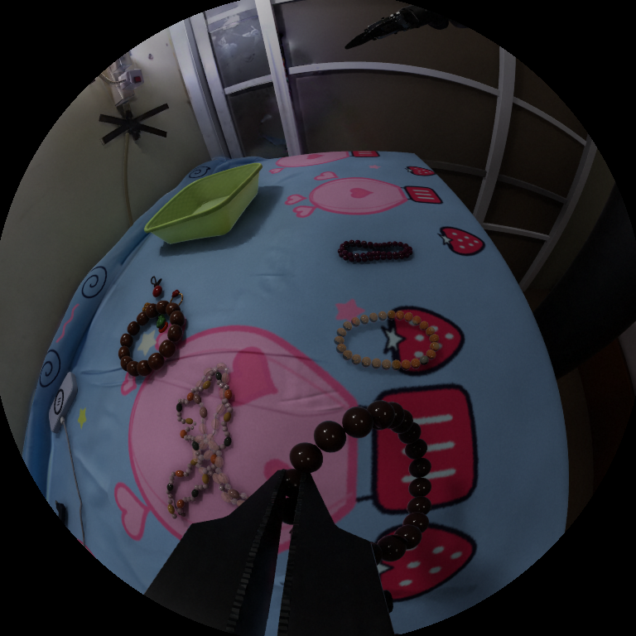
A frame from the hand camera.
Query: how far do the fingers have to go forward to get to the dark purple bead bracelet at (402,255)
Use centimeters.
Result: Around 15.4 centimeters to go.
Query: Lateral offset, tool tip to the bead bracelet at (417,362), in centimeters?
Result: Best guess: 8.0 centimeters right.
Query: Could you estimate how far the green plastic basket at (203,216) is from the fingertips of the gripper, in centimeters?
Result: Something like 30.2 centimeters.
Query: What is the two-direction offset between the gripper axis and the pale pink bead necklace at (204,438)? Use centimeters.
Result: Shift 8.0 centimeters left and 4.0 centimeters down.
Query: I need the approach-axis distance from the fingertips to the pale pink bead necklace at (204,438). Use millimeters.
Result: 83 millimeters ahead.
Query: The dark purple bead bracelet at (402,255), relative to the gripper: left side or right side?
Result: Confirmed: right.
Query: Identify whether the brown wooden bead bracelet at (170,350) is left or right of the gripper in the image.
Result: Left.
